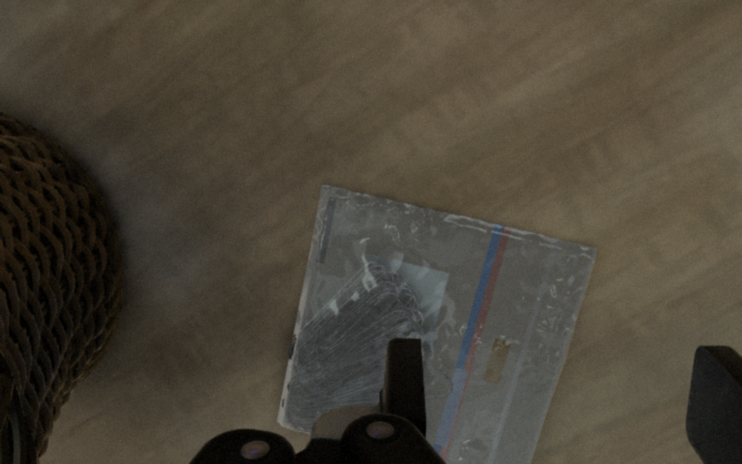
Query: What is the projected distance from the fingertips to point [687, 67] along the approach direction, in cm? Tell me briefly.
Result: Roughly 10.0 cm.
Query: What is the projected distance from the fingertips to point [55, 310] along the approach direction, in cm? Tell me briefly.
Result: Roughly 5.9 cm.
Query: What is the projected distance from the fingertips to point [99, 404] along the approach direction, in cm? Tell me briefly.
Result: Roughly 12.3 cm.
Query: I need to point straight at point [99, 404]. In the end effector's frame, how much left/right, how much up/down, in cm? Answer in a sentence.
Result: In the gripper's own frame, pointing the fingers straight at point [99, 404] calls for a shift of 15.4 cm left and 7.7 cm down.
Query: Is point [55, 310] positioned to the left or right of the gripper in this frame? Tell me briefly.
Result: Should be left.
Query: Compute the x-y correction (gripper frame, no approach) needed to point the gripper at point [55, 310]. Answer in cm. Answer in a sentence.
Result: The gripper should go 13.6 cm left and 1.1 cm down.
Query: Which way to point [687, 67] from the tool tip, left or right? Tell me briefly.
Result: right
